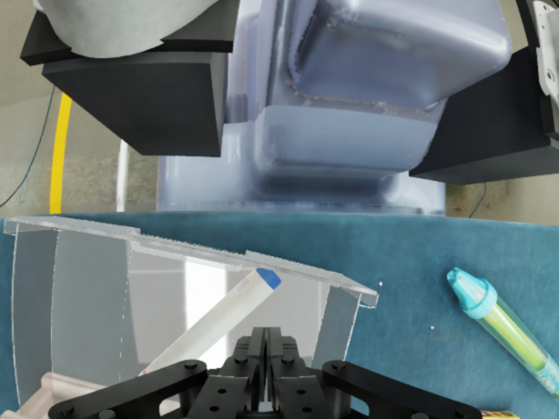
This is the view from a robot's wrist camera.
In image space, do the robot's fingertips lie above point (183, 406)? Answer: Yes.
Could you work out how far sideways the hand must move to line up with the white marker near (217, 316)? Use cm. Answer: Something like 3.0 cm left.
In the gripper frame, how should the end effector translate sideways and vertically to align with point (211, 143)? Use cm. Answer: Move the gripper 8.5 cm left and 17.0 cm up.
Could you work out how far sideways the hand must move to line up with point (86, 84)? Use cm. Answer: Something like 15.5 cm left.
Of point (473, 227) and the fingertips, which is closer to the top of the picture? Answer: Point (473, 227) is nearer the top of the picture than the fingertips.
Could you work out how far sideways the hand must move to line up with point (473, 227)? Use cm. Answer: Something like 17.4 cm right.
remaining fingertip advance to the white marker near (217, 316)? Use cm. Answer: That'd be 3.4 cm.
